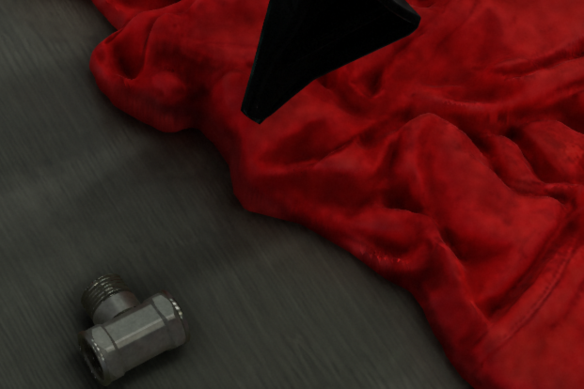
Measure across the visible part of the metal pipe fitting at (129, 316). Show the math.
True size ~ 4.5 cm
Opposite edges: (79, 344), (171, 295)
Size in pixels = sqrt((171 - 79)**2 + (344 - 295)**2) = 104 px
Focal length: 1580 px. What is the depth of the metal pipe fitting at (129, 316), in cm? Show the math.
Distance = focal length * true size / size in pixels = 1580 * 4.5 / 104 = 68.4 cm
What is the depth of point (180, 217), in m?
0.73
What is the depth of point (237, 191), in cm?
73.0
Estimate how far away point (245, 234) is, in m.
0.72
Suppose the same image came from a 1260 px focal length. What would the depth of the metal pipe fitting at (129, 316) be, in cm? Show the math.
Distance = focal length * true size / size in pixels = 1260 * 4.5 / 104 = 54.5 cm
